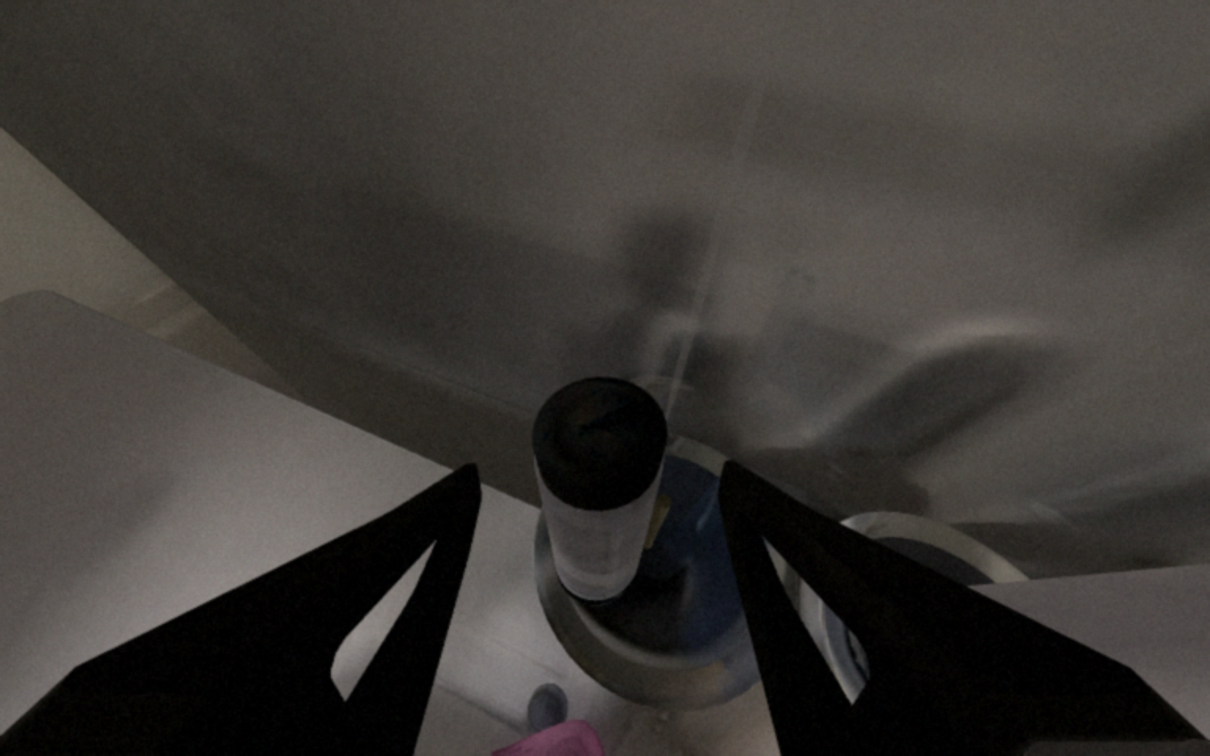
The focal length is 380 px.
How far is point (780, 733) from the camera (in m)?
0.08
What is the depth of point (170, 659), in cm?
4.3
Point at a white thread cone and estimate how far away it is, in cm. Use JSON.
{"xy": [594, 550], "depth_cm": 12.0}
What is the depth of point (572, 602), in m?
0.19
